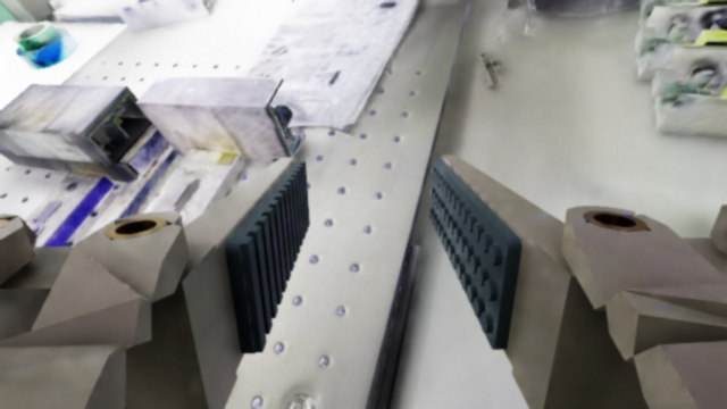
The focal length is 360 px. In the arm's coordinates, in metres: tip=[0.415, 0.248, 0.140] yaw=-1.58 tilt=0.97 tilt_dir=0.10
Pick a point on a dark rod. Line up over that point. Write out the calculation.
Dark rod: pixel (395, 349)
Where the gripper would land: (399, 312)
Offset right in the image ≈ -0.003 m
Offset up in the image ≈ -0.018 m
Image right, in the arm's axes = (cos(yaw), sin(yaw)) = (cos(-1.58), sin(-1.58)) = (-0.009, -1.000)
Image up, in the arm's axes = (-sin(yaw), cos(yaw)) = (1.000, -0.009)
Move = offset right × image right + offset up × image up = -0.003 × (-0.009, -1.000) + (-0.018) × (1.000, -0.009) = (-0.018, 0.003) m
New position = tip + move = (0.415, 0.248) + (-0.018, 0.003) = (0.397, 0.251) m
Distance to move = √((-0.018)² + 0.003²) = 0.018 m
Lined up to begin with (within 0.02 m)? 0.018 < 0.02, so yes
